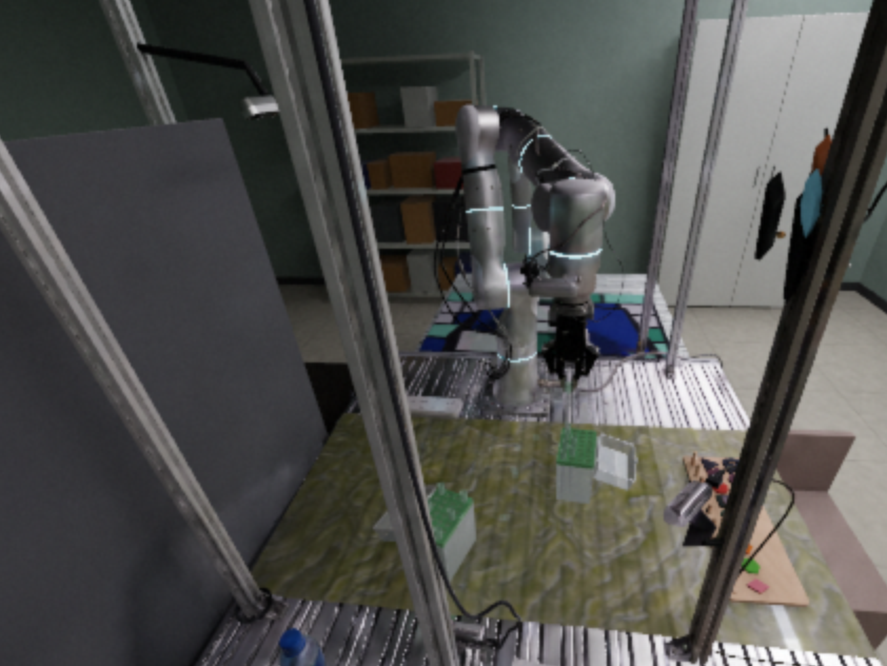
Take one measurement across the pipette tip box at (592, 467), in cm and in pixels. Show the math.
Real size ≈ 19.6 cm
Edge pixels: (556, 463), (635, 472)
Size in pixels = √((635 − 556)² + (472 − 463)²) = 80 px
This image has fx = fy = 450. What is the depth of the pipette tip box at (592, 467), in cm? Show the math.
Distance = focal length × real size / size in pixels = 450 × 19.6 / 80 = 110.2 cm
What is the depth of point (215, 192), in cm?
85.8
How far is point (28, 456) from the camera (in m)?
0.539
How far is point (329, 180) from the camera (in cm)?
25.9
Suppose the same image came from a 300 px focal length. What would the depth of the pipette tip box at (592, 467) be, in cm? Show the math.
Distance = focal length × real size / size in pixels = 300 × 19.6 / 80 = 73.5 cm
